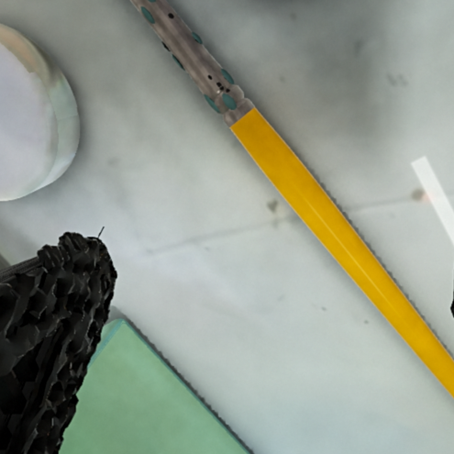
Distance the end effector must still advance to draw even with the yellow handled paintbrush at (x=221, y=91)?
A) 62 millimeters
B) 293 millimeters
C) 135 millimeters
A)
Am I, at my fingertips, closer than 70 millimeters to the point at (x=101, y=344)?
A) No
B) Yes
A)
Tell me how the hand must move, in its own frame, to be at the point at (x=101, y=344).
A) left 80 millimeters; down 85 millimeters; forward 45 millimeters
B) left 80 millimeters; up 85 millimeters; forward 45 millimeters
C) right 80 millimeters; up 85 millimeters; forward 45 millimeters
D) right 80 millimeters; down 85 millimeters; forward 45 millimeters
A)
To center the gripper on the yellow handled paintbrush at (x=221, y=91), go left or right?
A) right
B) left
B)
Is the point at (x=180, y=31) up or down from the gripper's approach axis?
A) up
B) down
A)
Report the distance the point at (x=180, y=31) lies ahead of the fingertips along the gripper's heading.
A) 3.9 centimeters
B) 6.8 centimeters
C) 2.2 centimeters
B)
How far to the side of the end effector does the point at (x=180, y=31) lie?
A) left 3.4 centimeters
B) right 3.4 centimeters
A)
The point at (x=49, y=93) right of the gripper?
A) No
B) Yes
A)
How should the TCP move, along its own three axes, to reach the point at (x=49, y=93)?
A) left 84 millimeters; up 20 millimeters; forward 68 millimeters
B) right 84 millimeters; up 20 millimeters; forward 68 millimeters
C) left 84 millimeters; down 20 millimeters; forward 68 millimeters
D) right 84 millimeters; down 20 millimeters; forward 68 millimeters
A)
